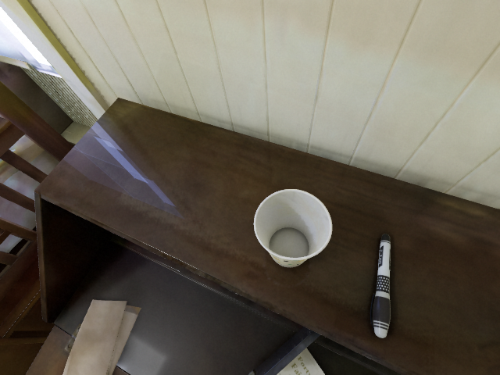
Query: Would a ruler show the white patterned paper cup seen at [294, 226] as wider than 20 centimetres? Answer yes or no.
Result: No.
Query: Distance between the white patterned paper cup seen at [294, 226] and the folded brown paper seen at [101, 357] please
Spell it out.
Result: Fifty-three centimetres.
